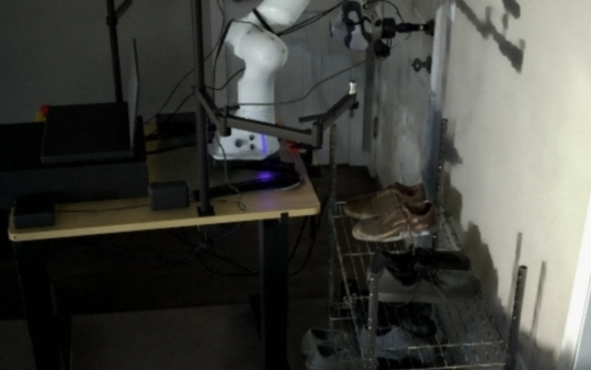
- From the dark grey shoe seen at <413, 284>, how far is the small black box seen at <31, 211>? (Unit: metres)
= 1.08
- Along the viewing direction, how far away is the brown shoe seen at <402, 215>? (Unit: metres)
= 2.88
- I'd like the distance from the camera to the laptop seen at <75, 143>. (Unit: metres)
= 2.61
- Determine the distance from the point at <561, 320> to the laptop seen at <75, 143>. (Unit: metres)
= 1.43
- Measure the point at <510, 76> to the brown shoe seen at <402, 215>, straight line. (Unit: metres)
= 0.63
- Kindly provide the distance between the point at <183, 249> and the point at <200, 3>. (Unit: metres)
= 1.84
